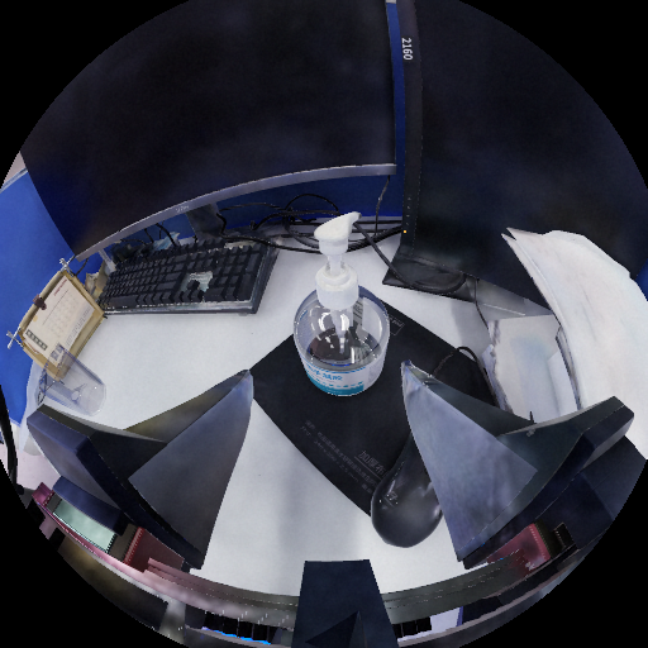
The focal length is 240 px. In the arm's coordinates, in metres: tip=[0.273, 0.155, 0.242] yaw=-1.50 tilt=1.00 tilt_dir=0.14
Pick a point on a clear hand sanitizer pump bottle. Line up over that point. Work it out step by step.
Clear hand sanitizer pump bottle: at (351, 367)
Going straight down, the gripper lands at: (343, 439)
Offset right in the image ≈ 0.010 m
Offset up in the image ≈ 0.044 m
Image right, in the arm's axes = (cos(yaw), sin(yaw)) = (cos(-1.50), sin(-1.50)) = (0.071, -0.997)
Image up, in the arm's axes = (-sin(yaw), cos(yaw)) = (0.997, 0.071)
Move = offset right × image right + offset up × image up = 0.010 × (0.071, -0.997) + 0.044 × (0.997, 0.071) = (0.045, -0.007) m
Goal = tip + move = (0.273, 0.155) + (0.045, -0.007) = (0.318, 0.148) m
Length of the move = √(0.045² + (-0.007)²) = 0.046 m
Lined up already (within 0.02 m)? 0.046 ≥ 0.02, so no
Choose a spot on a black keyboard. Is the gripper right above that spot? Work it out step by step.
Black keyboard: at (242, 270)
Going straight down, the gripper lands at: (343, 439)
Offset right in the image ≈ -0.129 m
Offset up in the image ≈ 0.212 m
Image right, in the arm's axes = (cos(yaw), sin(yaw)) = (cos(-1.50), sin(-1.50)) = (0.071, -0.997)
Image up, in the arm's axes = (-sin(yaw), cos(yaw)) = (0.997, 0.071)
Move = offset right × image right + offset up × image up = -0.129 × (0.071, -0.997) + 0.212 × (0.997, 0.071) = (0.202, 0.144) m
Goal = tip + move = (0.273, 0.155) + (0.202, 0.144) = (0.475, 0.299) m
Length of the move = √(0.202² + 0.144²) = 0.248 m
Lined up (within 0.02 m)? 0.248 ≥ 0.02, so no
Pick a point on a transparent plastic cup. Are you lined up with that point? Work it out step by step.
Transparent plastic cup: at (63, 368)
Going straight down, the gripper lands at: (343, 439)
Offset right in the image ≈ -0.359 m
Offset up in the image ≈ 0.021 m
Image right, in the arm's axes = (cos(yaw), sin(yaw)) = (cos(-1.50), sin(-1.50)) = (0.071, -0.997)
Image up, in the arm's axes = (-sin(yaw), cos(yaw)) = (0.997, 0.071)
Move = offset right × image right + offset up × image up = -0.359 × (0.071, -0.997) + 0.021 × (0.997, 0.071) = (-0.005, 0.359) m
Goal = tip + move = (0.273, 0.155) + (-0.005, 0.359) = (0.268, 0.514) m
Length of the move = √((-0.005)² + 0.359²) = 0.359 m
Lined up (within 0.02 m)? 0.359 ≥ 0.02, so no
